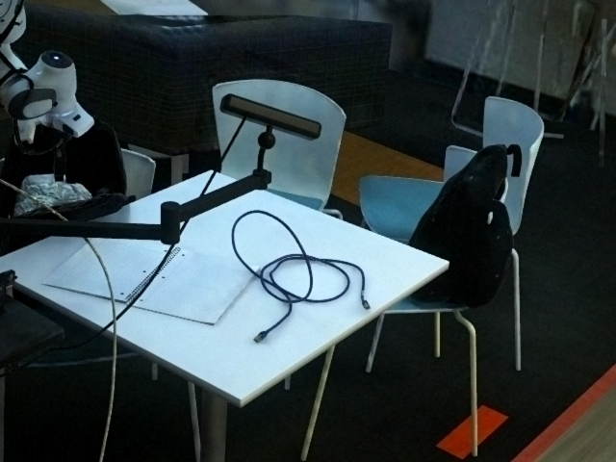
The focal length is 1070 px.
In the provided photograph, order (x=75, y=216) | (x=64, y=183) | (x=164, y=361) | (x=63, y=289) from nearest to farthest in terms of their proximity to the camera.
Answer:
(x=164, y=361) < (x=63, y=289) < (x=75, y=216) < (x=64, y=183)

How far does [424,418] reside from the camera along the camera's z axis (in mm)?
3193

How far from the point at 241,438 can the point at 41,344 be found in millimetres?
1086

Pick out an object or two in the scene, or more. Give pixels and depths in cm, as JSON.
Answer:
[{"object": "blue cable", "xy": [306, 258], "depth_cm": 221.6}, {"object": "black backpack", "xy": [476, 185], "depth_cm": 272.3}]

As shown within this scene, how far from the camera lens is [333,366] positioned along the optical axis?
3.41 metres

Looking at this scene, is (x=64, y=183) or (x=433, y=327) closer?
(x=64, y=183)

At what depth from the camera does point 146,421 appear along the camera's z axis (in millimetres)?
3095

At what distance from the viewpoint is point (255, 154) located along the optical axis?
3.53 m

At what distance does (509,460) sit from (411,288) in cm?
86.7

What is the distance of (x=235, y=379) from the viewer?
6.750 ft

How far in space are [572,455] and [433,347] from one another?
24.99 inches

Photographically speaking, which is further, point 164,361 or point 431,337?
point 431,337

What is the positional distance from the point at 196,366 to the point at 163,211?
0.55m

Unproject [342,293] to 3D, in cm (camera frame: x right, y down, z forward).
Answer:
(7.5, 13.7, 237.1)

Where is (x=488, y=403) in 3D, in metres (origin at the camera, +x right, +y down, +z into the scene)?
(0.551, 0.527, 3.281)

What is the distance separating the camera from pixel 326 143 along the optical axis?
133.60 inches

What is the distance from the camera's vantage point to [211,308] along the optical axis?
2.28 m

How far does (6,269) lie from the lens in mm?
2384
